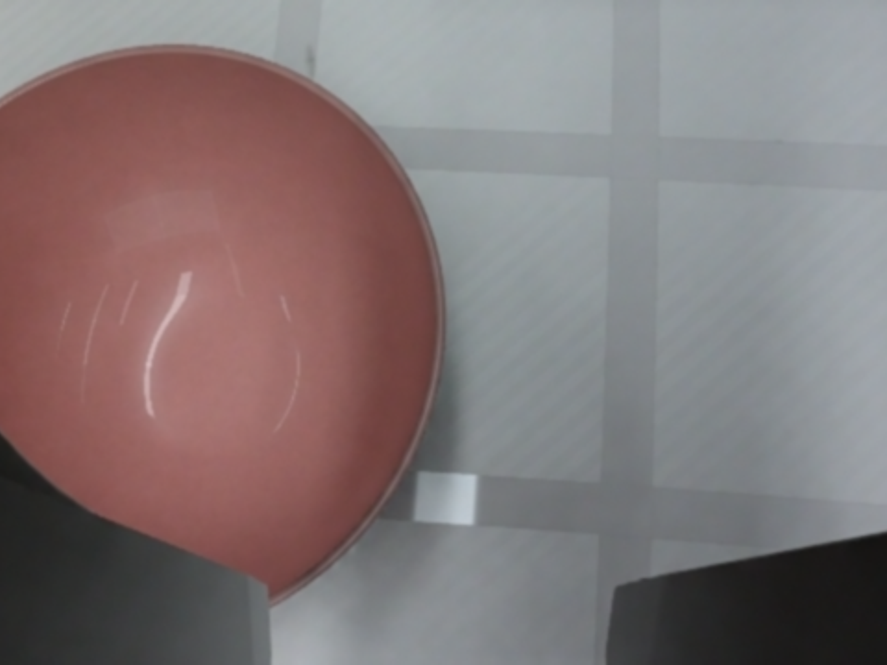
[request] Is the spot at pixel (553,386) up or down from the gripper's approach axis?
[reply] down
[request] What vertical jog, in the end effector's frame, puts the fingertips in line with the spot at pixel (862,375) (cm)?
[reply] down: 1.6
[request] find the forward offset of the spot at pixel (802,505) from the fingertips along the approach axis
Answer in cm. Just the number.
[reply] 8.4
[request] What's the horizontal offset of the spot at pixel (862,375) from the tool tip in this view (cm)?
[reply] right: 10.6
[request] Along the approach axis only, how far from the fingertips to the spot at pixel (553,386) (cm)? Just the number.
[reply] 10.6
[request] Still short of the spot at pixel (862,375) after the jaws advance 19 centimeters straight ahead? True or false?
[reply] false
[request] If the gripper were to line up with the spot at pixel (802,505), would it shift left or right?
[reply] right
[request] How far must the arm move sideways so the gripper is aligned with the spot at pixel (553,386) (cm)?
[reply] right: 3.6
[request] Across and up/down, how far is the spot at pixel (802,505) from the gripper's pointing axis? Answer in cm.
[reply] right: 9.0 / down: 4.1
